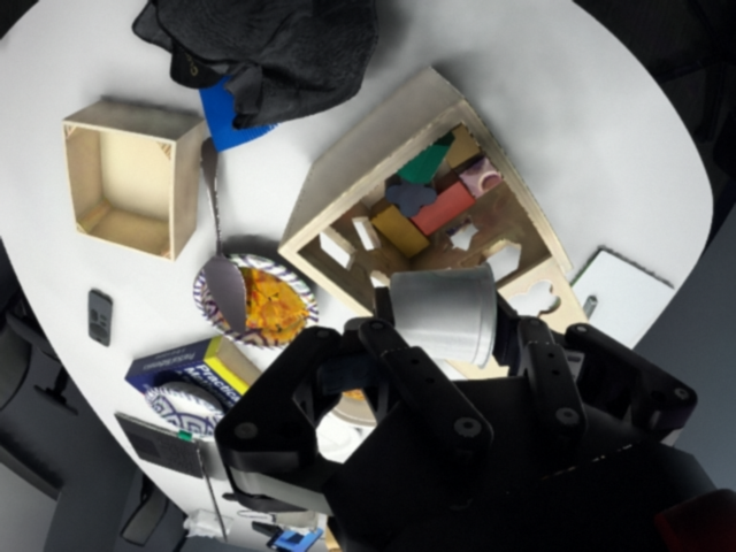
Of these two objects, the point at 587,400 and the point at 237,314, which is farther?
the point at 237,314

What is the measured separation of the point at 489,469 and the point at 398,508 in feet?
0.07

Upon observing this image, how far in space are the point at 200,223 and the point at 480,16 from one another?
13.52 inches

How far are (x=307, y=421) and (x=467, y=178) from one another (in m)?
0.27

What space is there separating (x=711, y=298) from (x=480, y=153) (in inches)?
64.95

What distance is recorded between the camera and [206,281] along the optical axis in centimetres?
36.8

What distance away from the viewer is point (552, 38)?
0.771ft

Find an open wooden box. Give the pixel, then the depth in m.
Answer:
(160, 154), 0.308 m

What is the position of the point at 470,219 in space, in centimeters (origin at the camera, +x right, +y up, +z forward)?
(9.8, 5.4, 33.1)

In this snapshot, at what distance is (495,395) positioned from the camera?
9.0 cm

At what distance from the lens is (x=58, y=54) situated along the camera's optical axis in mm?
227

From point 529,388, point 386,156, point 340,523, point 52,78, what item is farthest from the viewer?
point 52,78

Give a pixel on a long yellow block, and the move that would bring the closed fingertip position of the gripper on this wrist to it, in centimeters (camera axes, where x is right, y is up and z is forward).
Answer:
(389, 217), offset (-1.2, 6.5, 15.1)

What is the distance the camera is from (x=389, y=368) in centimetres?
9.6

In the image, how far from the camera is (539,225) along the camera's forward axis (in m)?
0.20

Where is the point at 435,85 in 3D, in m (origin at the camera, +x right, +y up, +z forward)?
(0.042, 0.120, 0.203)

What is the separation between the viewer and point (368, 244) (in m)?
0.38

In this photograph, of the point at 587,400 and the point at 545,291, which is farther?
the point at 545,291

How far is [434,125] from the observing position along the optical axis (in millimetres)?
164
